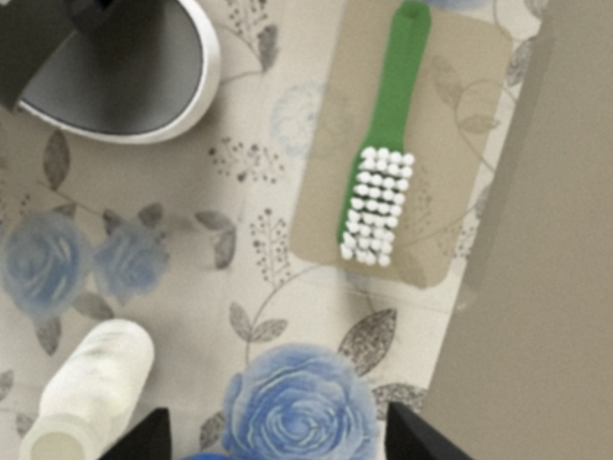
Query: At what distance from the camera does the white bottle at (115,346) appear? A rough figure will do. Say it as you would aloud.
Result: twenty-four centimetres
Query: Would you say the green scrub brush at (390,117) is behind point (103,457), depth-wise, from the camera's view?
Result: yes
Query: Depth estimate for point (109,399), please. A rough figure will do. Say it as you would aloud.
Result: twenty-one centimetres
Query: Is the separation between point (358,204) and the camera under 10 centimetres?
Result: no
